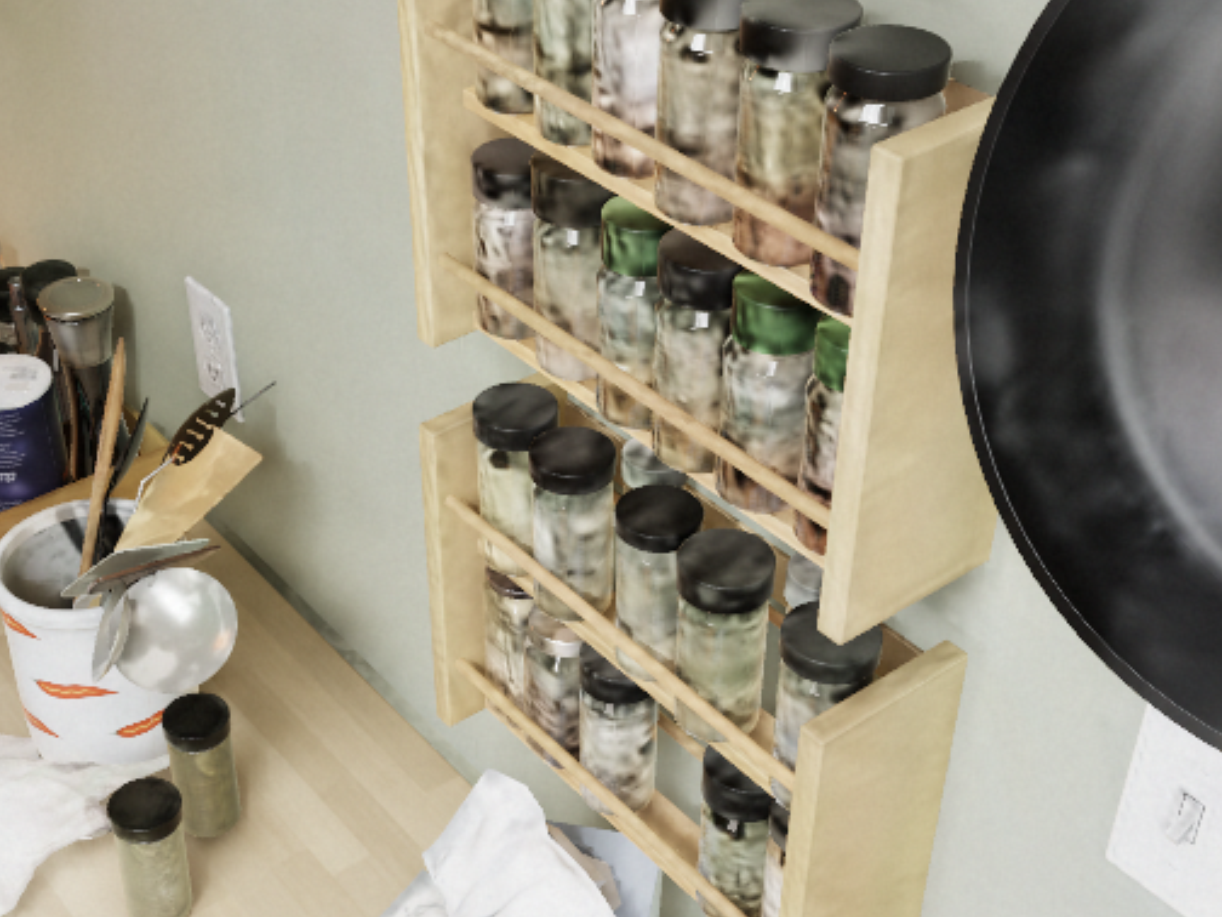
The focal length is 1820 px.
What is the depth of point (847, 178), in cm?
69.6
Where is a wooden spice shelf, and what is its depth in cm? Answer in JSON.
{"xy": [864, 762], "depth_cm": 86.1}
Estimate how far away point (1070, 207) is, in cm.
57.6
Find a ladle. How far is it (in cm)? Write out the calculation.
Position in the image: (185, 629)
Opposite edges: (168, 693), (188, 567)
Span in pixels = sqrt((188 - 168)**2 + (693 - 567)**2) = 128 px
Physical span ~ 8.9 cm
Depth = focal length * physical span / span in pixels = 1820 * 8.9 / 128 = 126.5 cm
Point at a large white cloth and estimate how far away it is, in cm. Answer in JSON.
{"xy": [490, 881], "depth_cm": 111.3}
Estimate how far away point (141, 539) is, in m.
1.34
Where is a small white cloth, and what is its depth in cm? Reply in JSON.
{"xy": [1, 804], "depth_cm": 130.7}
